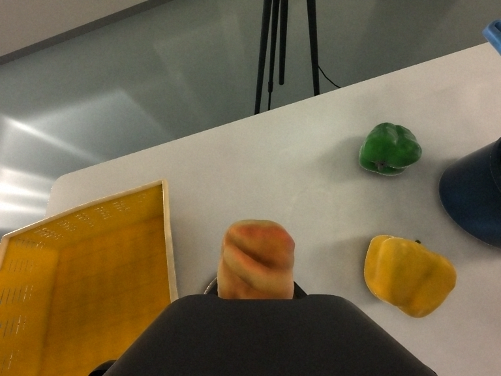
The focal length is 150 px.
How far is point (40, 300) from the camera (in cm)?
28.2
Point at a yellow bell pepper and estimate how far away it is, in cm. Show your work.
Position in the image: (414, 271)
Opposite edges: (389, 303), (423, 246)
Apparent size = √((423 − 389)² + (303 − 246)²) = 66 px
Real size ≈ 8.1 cm
Distance from the camera = focal length × real size ÷ apparent size = 150 × 8.1 ÷ 66 = 18.4 cm
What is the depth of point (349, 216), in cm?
26.7
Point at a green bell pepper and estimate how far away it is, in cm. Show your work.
Position in the image: (386, 149)
Opposite edges: (383, 174), (399, 125)
Apparent size = √((399 − 383)² + (174 − 125)²) = 52 px
Real size ≈ 8.7 cm
Distance from the camera = focal length × real size ÷ apparent size = 150 × 8.7 ÷ 52 = 25.1 cm
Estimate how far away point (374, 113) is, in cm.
32.6
